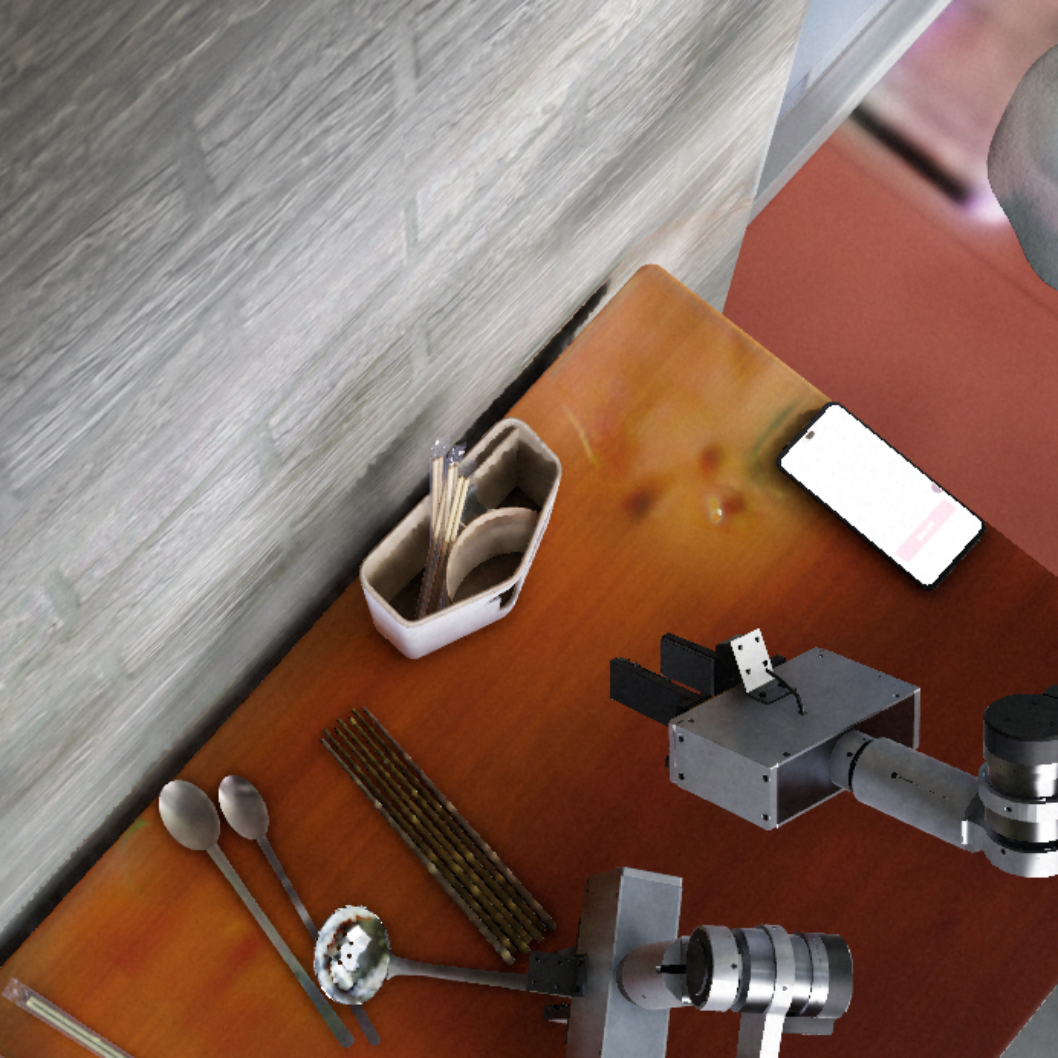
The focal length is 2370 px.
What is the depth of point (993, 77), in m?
2.834
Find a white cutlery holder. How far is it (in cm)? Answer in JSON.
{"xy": [497, 558], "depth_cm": 188.5}
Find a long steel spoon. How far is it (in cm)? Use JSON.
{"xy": [201, 834], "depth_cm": 183.5}
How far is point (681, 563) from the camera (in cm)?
188.4
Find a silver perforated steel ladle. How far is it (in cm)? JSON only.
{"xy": [372, 951], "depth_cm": 179.7}
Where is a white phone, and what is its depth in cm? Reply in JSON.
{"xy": [823, 460], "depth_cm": 189.3}
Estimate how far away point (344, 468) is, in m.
1.719
